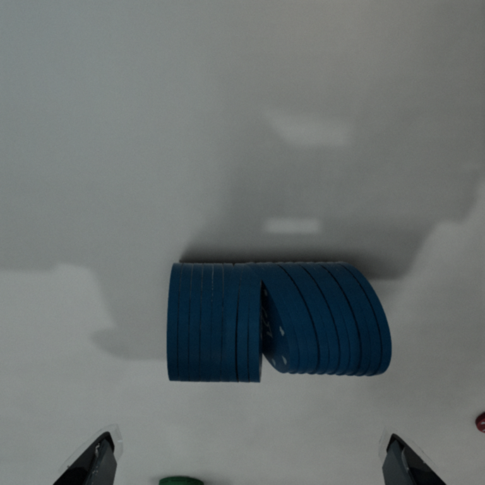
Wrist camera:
With a tolerance of 40 mm, is the gripper pointed at pixel (x=89, y=312)? (Y/N) Answer: N
If the gripper were to line up with pixel (x=397, y=208), would it shift left or right? Tell me briefly. Answer: Right.
How far is pixel (x=69, y=211) from my fingertips, in millimetres? Tell me briefly. Answer: roughly 88 mm
Depth reading at pixel (x=89, y=312), in millimetres? Tell me briefly. Answer: Looks like 170 mm.
